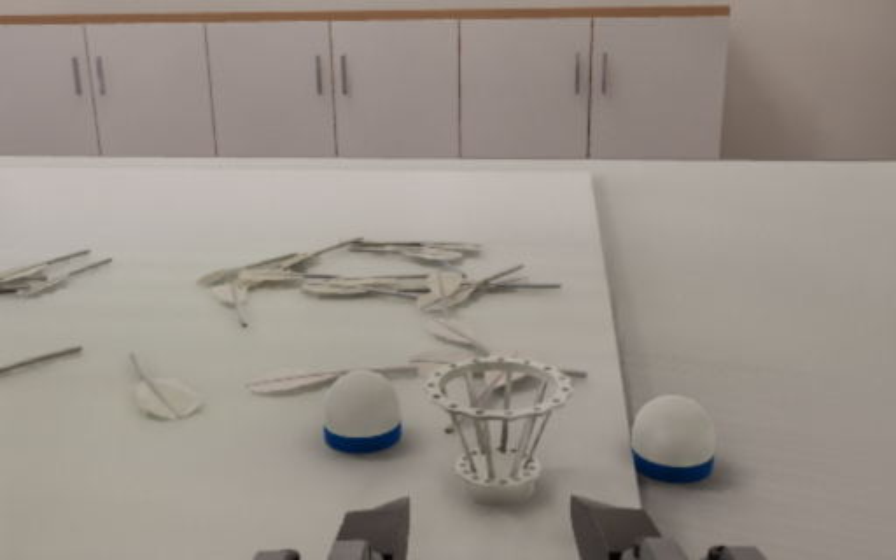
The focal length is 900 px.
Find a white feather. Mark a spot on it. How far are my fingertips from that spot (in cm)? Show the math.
Where the fingertips would meet: pixel (490, 507), depth ≈ 23.2 cm
White feather: pixel (291, 382), depth ≈ 34.9 cm
Forward = object depth - fingertip depth = 34.9 - 23.2 = 11.7 cm
Right of the fingertips ≈ -7.2 cm
Down from the fingertips ≈ -1.9 cm
Distance = √(forward² + right² + down²) = √(11.7² + (-7.2)² + (-1.9)²) = 13.9 cm
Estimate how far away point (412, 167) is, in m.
0.841
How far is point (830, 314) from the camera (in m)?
0.435
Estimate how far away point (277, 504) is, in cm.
26.8
